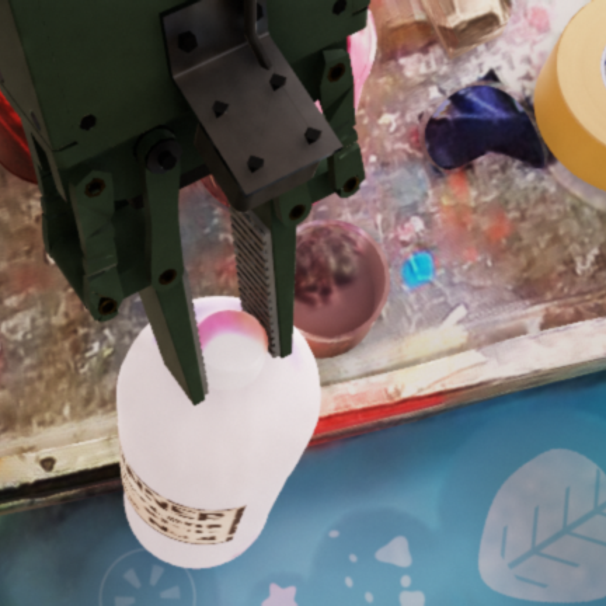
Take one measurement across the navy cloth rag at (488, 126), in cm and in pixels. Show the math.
True span ≈ 7.6 cm
Endpoints: (425, 128), (534, 126)
Span in pixels = √((534 − 425)² + (128 − 126)²) = 109 px
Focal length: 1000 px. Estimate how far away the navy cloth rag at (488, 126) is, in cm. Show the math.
Depth = focal length × true span / span in pixels = 1000 × 7.6 / 109 = 69.7 cm
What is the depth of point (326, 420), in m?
0.62
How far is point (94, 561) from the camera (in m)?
0.62
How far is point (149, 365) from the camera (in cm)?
38.4
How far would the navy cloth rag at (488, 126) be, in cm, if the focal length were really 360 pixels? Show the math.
Depth = focal length × true span / span in pixels = 360 × 7.6 / 109 = 25.1 cm
